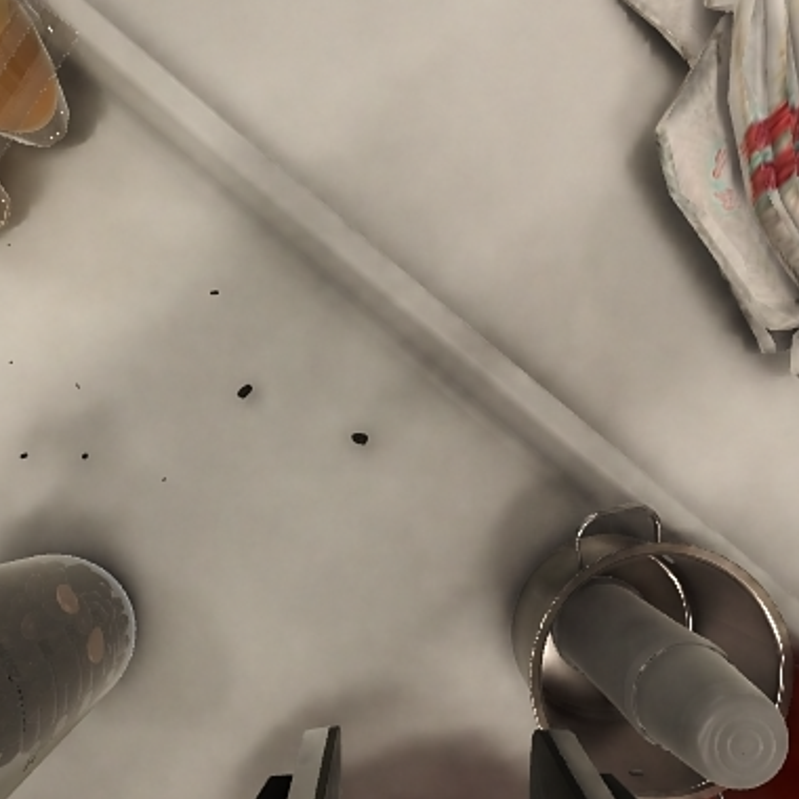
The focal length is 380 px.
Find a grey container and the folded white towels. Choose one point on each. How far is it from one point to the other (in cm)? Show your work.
Grey container: pixel (625, 650), depth ≈ 13.1 cm
Folded white towels: pixel (787, 34), depth ≈ 12.7 cm
Difference across the image ≈ 21.5 cm
Depth difference = 13.1 - 12.7 = 0.4 cm
Straight-line distance = √(difference across the image² + depth difference²) = √(21.5² + 0.4²) = 21.5 cm
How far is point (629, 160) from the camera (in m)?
0.181
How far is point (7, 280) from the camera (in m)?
0.171
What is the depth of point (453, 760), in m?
0.178
